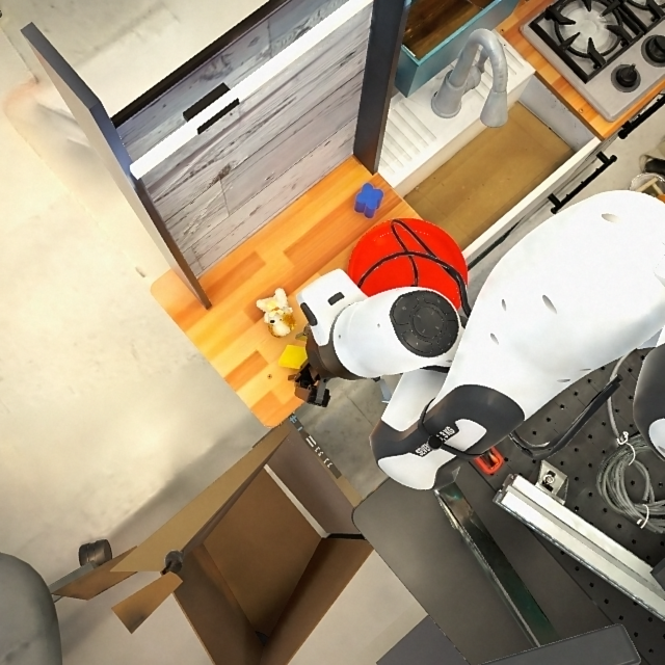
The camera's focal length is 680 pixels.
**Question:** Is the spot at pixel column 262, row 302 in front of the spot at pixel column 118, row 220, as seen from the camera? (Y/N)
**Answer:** Y

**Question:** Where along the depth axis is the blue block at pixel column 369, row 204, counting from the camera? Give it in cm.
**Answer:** 102.5

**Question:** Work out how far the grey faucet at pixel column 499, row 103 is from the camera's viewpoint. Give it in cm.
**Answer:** 92.9

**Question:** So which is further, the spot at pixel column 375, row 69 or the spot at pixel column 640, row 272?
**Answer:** spot at pixel column 375, row 69

